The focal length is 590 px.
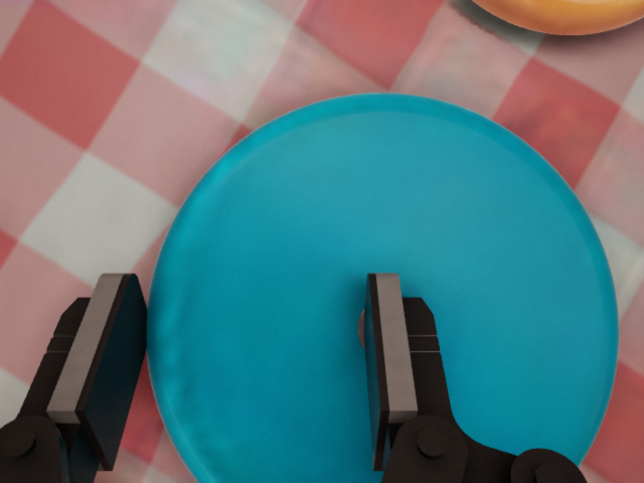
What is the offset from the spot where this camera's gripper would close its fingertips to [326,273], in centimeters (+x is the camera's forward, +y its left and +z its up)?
(0.5, -1.7, 0.8)

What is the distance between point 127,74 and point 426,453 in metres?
0.12

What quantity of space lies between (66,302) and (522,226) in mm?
120

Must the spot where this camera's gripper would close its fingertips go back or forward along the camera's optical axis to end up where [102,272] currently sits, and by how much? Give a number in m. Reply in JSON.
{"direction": "forward", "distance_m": 0.022}

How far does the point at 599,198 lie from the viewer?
0.553ft

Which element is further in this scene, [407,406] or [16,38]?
[16,38]

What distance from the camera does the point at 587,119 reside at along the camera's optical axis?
0.17 meters

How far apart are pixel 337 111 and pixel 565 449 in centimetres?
9.9

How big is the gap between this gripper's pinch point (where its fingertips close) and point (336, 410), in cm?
3.1

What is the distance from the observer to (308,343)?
0.466 feet

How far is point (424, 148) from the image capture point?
0.481 feet

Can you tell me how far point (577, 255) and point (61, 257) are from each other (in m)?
0.13

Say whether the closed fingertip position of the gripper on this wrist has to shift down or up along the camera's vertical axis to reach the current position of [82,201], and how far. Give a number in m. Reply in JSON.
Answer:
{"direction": "up", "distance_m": 0.027}

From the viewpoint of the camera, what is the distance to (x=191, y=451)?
139 mm

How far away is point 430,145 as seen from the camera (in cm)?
14.7

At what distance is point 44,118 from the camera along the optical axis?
0.526ft

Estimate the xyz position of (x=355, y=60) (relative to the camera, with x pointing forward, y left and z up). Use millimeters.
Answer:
(166, -9, 50)

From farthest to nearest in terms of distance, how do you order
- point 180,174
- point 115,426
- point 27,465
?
point 180,174 → point 115,426 → point 27,465

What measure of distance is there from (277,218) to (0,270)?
0.255 feet

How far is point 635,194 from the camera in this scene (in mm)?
169

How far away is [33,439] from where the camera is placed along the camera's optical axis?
9.9 centimetres

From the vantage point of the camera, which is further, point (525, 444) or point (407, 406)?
point (525, 444)

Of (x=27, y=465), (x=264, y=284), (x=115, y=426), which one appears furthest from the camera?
(x=264, y=284)

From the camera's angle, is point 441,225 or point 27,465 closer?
point 27,465

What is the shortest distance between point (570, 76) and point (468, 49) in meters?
0.03

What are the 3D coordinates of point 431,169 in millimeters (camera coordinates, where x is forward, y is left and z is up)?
(146, -27, 18)

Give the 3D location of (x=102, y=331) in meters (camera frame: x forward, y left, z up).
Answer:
(0.119, 0.044, -0.018)
